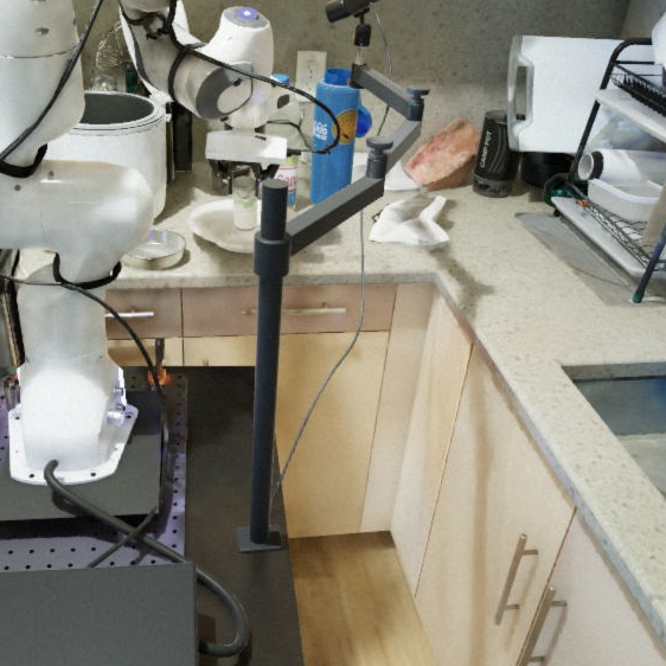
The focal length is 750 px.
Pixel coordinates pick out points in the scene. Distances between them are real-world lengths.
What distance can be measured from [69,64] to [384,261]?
792mm

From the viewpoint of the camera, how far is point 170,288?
1384 mm

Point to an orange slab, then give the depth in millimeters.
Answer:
[454, 162], 1833 millimeters

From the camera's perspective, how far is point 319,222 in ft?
2.69

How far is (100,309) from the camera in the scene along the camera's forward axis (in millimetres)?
997

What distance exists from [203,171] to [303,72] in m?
0.33

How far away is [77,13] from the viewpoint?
65.65 inches

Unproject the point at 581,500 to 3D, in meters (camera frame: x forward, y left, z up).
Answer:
(0.963, -0.316, -0.214)

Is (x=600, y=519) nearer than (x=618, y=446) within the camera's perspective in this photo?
Yes

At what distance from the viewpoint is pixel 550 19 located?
189.3cm

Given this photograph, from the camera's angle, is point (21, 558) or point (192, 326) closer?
point (21, 558)

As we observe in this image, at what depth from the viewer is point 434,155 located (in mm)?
1871

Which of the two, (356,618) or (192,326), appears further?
(356,618)

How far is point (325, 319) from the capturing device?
5.015 feet

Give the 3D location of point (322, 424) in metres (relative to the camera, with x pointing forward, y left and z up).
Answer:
(1.673, 0.023, -0.206)

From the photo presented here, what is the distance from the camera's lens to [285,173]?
1.59 meters

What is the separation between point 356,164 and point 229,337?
640 millimetres

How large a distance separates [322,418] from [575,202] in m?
0.74
